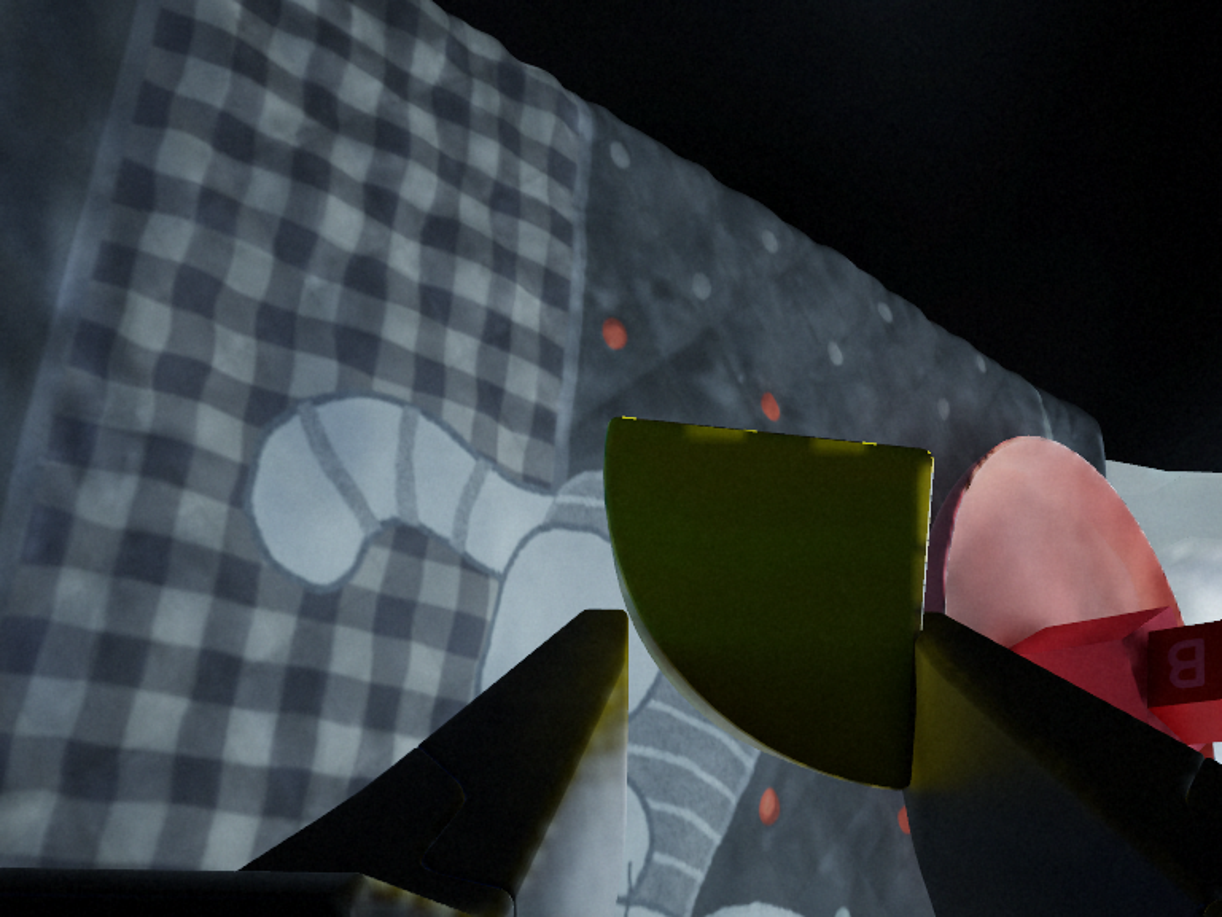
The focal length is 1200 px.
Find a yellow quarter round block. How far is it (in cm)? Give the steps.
Pixel: (796, 567)
Opposite edges: (748, 744), (770, 433)
Size in pixels = sqrt((770 - 748)^2 + (744 - 433)^2) = 312 px
True size: about 2.6 cm
Depth = focal length * true size / size in pixels = 1200 * 2.6 / 312 = 10.0 cm
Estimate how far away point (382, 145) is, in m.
0.308
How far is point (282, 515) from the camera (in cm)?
26.1
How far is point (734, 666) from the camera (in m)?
0.100
